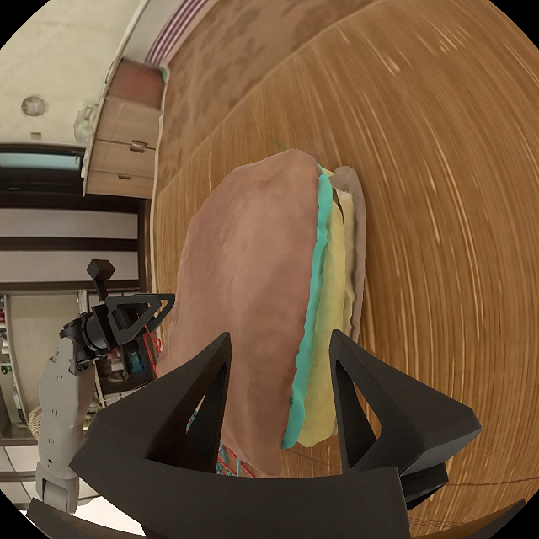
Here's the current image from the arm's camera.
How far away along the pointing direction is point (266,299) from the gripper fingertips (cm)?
4.7 centimeters.
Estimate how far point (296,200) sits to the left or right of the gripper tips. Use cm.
1.1 centimeters right.
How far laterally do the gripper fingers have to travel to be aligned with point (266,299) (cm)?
0.9 centimeters left.
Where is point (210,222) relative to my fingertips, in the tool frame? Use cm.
6.9 centimeters left; 2.0 centimeters up; 14.6 centimeters forward.
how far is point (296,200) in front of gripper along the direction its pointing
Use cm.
8.1 centimeters.
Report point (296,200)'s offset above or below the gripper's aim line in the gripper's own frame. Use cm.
5.3 centimeters up.
